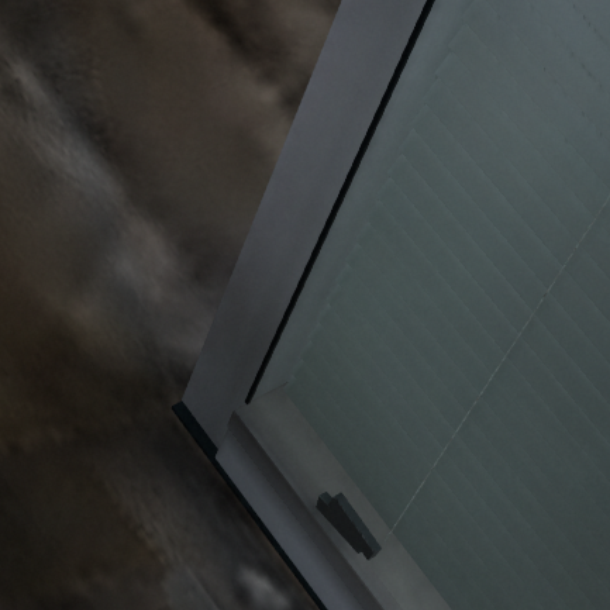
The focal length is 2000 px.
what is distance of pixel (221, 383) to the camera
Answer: 1405 mm
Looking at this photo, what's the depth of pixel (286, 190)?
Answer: 1237 mm
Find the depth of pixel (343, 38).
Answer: 1128 mm
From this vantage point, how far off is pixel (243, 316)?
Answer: 1343 mm
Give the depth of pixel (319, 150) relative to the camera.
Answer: 1191 mm
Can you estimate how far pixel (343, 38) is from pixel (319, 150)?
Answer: 86 mm
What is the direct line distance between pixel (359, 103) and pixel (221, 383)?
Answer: 327 mm
